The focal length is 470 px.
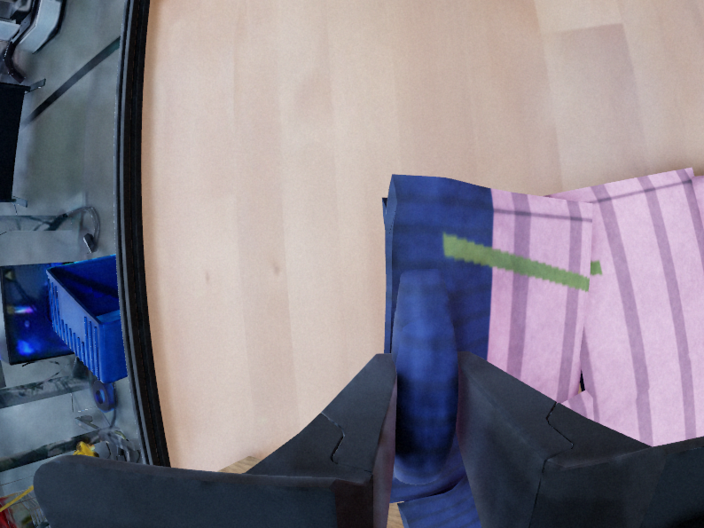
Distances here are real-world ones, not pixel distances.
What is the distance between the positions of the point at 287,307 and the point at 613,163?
21.3 cm

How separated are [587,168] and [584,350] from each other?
100 mm

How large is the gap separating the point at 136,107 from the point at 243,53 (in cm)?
13.6

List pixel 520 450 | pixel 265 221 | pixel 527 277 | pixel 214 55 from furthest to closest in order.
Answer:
pixel 214 55, pixel 265 221, pixel 527 277, pixel 520 450

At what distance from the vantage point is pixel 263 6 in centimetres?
31.0

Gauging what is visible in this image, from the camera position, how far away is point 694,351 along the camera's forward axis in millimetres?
155

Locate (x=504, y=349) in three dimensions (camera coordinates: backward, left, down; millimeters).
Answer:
(-129, -44, 24)

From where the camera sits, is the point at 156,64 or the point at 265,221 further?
the point at 156,64

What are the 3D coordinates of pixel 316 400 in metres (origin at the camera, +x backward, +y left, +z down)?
(-0.297, 0.023, 0.089)

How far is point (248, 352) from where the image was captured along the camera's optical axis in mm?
329

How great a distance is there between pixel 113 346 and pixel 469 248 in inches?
49.06

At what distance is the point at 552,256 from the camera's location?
13.7 cm

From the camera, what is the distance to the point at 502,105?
0.737ft

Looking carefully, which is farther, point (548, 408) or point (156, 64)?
point (156, 64)

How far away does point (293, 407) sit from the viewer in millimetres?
309

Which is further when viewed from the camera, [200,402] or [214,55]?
[200,402]

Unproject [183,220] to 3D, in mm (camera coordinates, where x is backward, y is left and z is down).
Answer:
(-362, 136, -35)

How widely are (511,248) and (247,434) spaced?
27.6 cm

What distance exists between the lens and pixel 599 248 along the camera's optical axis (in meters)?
0.151

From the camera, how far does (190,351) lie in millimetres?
366

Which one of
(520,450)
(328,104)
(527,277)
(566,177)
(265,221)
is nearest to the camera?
(520,450)

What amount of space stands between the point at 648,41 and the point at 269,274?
0.267m

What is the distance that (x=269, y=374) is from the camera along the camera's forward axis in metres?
0.319
